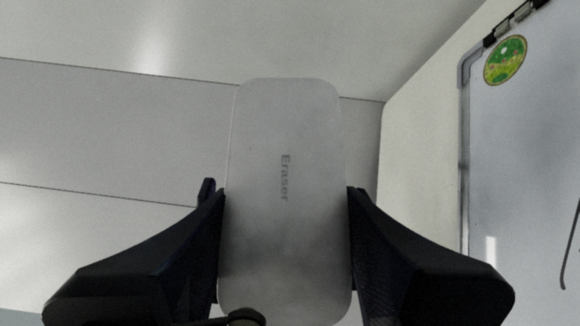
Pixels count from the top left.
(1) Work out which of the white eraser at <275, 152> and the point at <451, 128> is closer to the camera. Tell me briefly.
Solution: The white eraser at <275, 152>.
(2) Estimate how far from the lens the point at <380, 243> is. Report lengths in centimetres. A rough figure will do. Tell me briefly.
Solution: Estimated at 7 centimetres.
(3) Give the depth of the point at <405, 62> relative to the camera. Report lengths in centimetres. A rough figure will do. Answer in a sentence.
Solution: I'd estimate 49 centimetres.
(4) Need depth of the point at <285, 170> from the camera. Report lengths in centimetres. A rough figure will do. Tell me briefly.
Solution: Approximately 11 centimetres.
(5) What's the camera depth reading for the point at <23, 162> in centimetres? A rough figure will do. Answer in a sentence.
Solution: I'd estimate 74 centimetres.
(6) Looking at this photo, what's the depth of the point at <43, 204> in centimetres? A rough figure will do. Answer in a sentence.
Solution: It's roughly 76 centimetres from the lens.
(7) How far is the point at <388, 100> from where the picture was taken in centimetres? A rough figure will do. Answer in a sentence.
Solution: I'd say 64 centimetres.
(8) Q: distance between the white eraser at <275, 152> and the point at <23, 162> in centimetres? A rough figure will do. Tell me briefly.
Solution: Looks like 107 centimetres.
